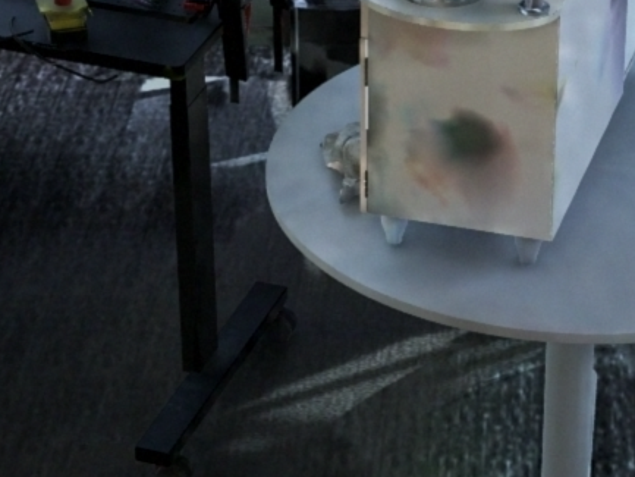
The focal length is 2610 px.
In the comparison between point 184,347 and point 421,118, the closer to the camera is point 421,118.
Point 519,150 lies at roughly 3.81 m from the camera.
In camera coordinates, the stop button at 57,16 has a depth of 4.27 m.
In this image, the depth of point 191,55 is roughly 4.25 m.
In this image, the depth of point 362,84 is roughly 3.84 m.
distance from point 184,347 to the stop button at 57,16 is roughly 0.81 m
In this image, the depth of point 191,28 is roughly 4.33 m.
